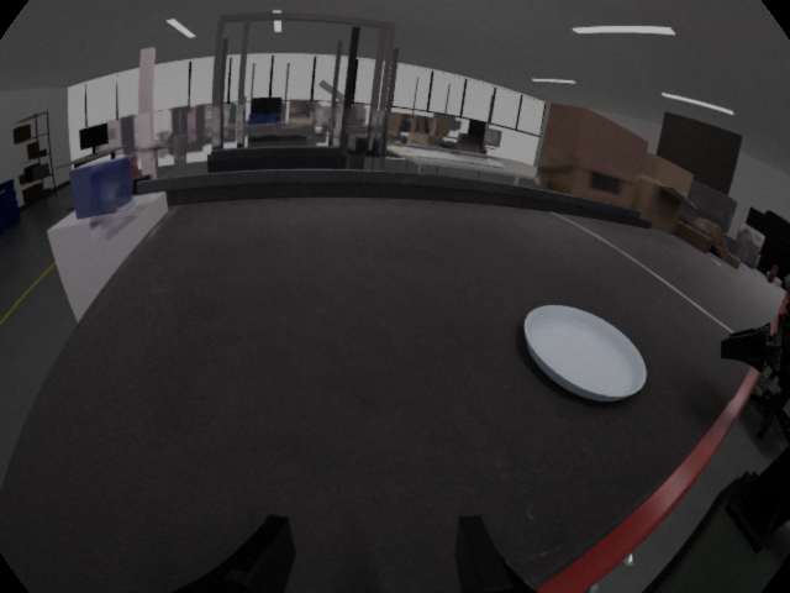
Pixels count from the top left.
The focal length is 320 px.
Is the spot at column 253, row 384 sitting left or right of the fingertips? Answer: Left.
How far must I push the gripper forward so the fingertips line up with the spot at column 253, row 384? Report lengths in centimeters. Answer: Approximately 18.2 centimeters.
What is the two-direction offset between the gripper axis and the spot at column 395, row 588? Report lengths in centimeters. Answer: Right: 0.9 centimeters and down: 10.4 centimeters.
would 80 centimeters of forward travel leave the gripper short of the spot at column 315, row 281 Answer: No.
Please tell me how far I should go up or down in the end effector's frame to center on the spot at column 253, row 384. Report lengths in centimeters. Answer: Down: 1.7 centimeters.
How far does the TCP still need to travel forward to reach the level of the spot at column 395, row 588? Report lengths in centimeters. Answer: Approximately 2.9 centimeters.
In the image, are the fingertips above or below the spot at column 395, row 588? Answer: Above.
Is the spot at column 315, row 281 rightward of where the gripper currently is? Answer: No.
